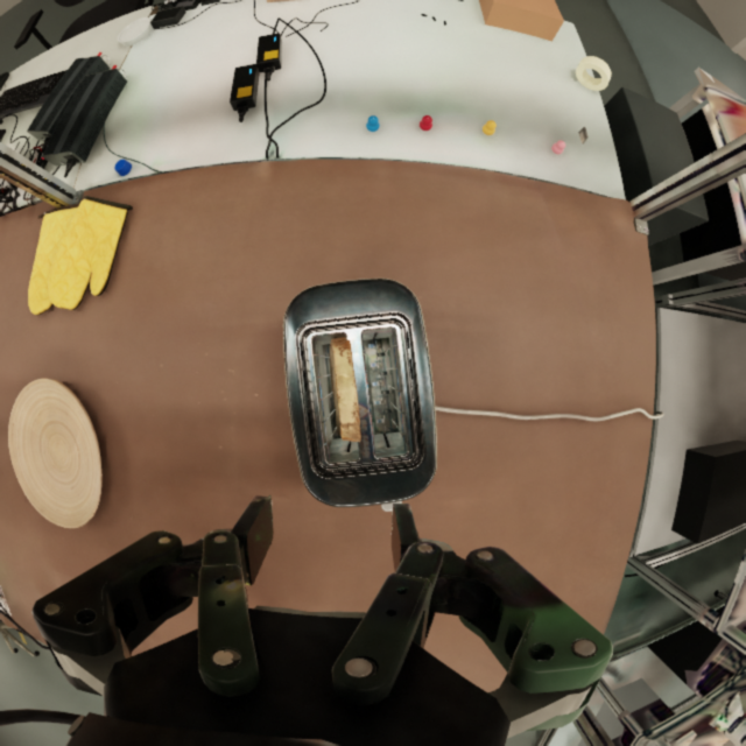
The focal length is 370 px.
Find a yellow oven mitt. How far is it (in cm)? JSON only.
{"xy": [68, 283], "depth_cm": 52.1}
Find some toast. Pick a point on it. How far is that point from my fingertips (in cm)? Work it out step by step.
Where the fingertips would meet: at (334, 521), depth: about 15.5 cm
Toast: at (338, 381), depth: about 34.8 cm
Ahead = object depth - fingertip depth = 34.8 - 15.5 = 19.3 cm
Right of the fingertips: about -1.6 cm
Down from the fingertips: about -5.8 cm
Total distance = sqrt(ahead^2 + right^2 + down^2) = sqrt(19.3^2 + (-1.6)^2 + (-5.8)^2) = 20.2 cm
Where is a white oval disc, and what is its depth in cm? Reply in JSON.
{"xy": [128, 35], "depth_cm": 52.6}
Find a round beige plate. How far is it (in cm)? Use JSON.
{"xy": [56, 448], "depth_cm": 53.6}
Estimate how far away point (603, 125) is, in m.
0.587
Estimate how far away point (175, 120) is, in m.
0.560
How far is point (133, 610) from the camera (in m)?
0.076
